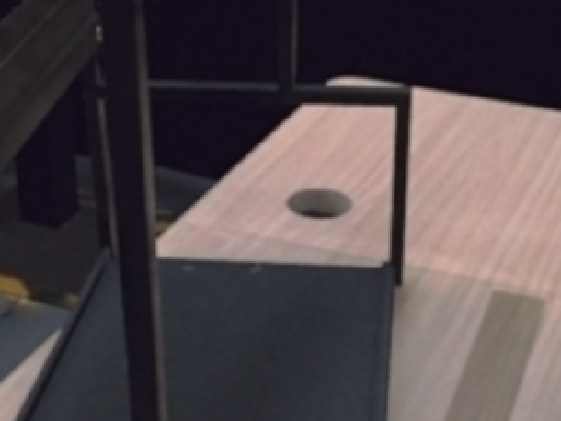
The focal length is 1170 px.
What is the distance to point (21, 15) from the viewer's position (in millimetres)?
580

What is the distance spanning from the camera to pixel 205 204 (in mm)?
876

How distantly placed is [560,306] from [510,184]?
17.3 centimetres

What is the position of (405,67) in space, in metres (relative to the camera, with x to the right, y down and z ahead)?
(0.196, -0.226, 1.854)

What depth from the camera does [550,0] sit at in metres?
1.73

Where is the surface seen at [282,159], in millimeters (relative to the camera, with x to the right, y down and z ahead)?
(1, -42, 949)

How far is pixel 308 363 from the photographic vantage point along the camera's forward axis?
0.68 meters

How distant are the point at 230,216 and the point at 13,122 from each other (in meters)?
0.30

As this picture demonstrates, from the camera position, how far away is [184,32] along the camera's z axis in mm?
2026

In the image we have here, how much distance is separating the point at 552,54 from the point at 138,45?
1531mm

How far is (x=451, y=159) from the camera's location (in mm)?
953

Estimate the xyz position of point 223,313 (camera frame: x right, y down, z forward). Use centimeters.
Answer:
(-3.6, 6.4, 72.9)

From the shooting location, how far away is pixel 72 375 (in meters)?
0.67

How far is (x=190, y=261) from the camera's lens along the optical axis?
0.79 m

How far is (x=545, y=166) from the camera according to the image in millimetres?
944

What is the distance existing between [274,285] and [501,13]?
1.12m
